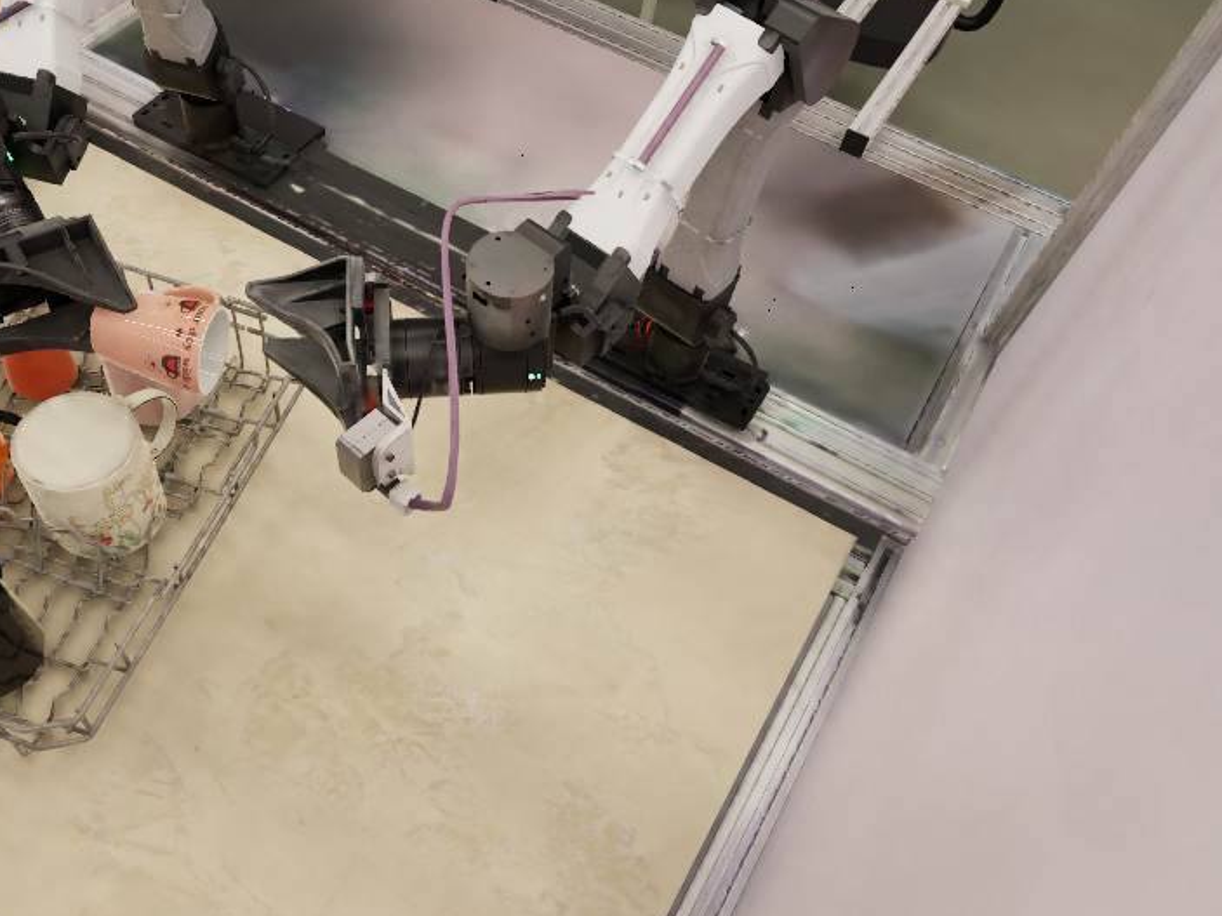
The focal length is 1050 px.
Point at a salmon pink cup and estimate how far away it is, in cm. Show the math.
Location: (152, 343)
Opposite edges: (92, 313), (227, 347)
Span in the image = √((227 − 92)² + (347 − 313)²) = 139 px
Physical span ≈ 10.4 cm
Distance from the camera = focal length × physical span ÷ span in the image = 1050 × 10.4 ÷ 139 = 78.6 cm
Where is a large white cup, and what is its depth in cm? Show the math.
Location: (73, 485)
Opposite edges: (10, 454), (157, 472)
Span in the image = √((157 − 10)² + (472 − 454)²) = 148 px
Physical span ≈ 11.8 cm
Distance from the camera = focal length × physical span ÷ span in the image = 1050 × 11.8 ÷ 148 = 83.7 cm
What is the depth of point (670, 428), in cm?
108.8
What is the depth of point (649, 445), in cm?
105.9
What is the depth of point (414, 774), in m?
0.859
